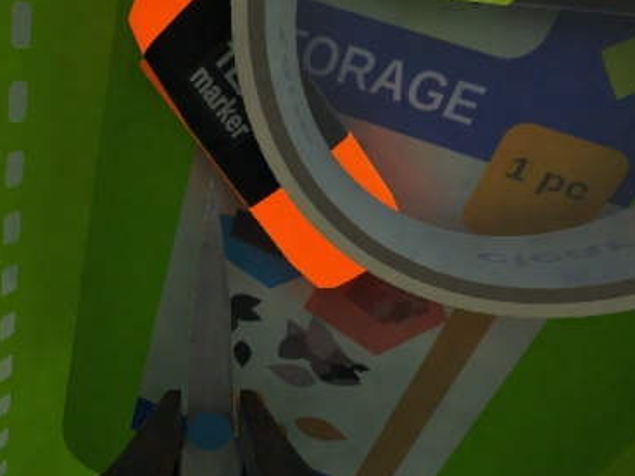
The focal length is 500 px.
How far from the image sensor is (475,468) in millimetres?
143

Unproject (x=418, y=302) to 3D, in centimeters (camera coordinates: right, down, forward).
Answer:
(2.3, 1.6, 12.7)

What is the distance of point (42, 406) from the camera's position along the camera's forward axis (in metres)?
0.14

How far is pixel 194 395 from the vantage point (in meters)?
0.10

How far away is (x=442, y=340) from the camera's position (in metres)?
0.13

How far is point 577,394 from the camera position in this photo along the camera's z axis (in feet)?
0.43

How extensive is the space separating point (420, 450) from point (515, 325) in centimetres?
4.5

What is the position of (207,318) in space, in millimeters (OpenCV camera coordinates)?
(-22, 16, 96)

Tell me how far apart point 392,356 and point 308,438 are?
1.51 inches

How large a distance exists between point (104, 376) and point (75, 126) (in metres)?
0.08

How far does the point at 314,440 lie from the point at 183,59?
0.356 ft

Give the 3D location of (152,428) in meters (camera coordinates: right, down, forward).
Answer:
(-0.029, 0.034, 0.083)

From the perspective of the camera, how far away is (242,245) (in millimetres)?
127

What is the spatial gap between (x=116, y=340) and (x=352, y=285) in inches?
2.88

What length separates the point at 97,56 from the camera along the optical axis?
0.345 ft

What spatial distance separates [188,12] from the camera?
0.10 metres

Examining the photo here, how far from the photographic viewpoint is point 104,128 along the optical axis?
0.379 ft
